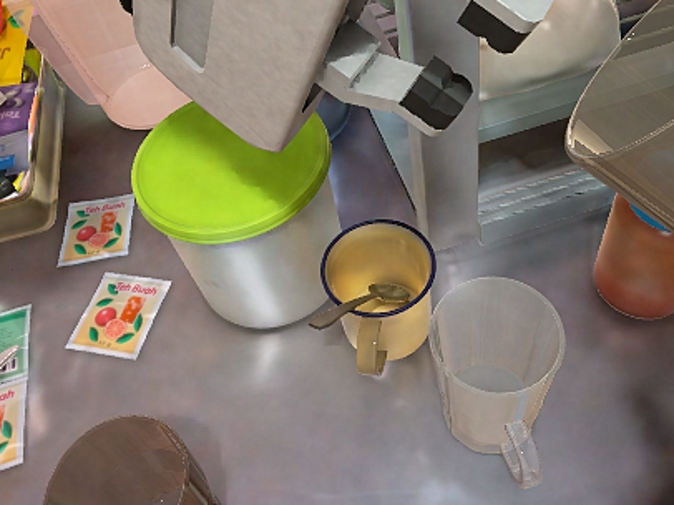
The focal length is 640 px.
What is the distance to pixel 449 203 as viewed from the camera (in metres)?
0.494

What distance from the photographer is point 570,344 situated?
484mm

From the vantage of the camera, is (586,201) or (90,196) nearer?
(586,201)

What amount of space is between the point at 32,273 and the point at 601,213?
0.520 meters

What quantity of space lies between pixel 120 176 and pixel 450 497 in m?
0.446

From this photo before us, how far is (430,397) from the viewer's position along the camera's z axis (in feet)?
1.568

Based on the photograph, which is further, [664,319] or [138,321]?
[138,321]

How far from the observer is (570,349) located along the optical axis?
0.482 m

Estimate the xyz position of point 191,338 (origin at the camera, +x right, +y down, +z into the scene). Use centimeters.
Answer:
(-12.0, 7.0, 53.8)

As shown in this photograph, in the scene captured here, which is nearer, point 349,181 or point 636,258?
point 636,258

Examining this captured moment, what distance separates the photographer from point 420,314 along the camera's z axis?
1.512ft

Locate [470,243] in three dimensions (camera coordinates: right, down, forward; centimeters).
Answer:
(11.7, -0.8, 55.0)

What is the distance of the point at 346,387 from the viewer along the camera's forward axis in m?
0.493

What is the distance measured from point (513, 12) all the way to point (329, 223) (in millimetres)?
340

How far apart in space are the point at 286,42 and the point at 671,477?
39.0 cm

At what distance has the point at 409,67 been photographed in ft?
0.702

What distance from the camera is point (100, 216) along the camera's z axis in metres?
0.627

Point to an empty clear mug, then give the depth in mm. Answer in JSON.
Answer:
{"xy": [507, 338], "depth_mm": 439}
